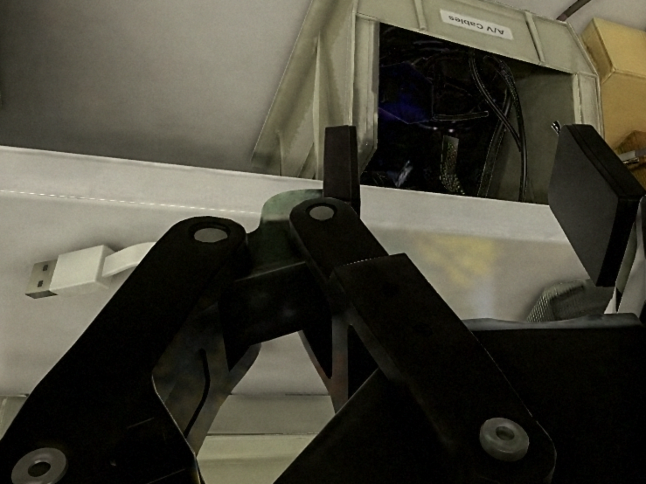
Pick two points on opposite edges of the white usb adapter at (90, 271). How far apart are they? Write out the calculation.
Real size ≈ 1.5 cm
Endpoints: (86, 248), (94, 291)
Apparent size = sqrt((94 - 86)^2 + (291 - 248)^2) = 44 px
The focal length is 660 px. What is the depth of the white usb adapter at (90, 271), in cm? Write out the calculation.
Depth = focal length * real size / apparent size = 660 * 1.5 / 44 = 22.5 cm
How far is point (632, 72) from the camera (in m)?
0.55
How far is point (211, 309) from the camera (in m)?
0.10
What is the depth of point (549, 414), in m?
0.08
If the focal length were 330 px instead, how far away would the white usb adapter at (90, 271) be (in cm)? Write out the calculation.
Depth = focal length * real size / apparent size = 330 * 1.5 / 44 = 11.2 cm
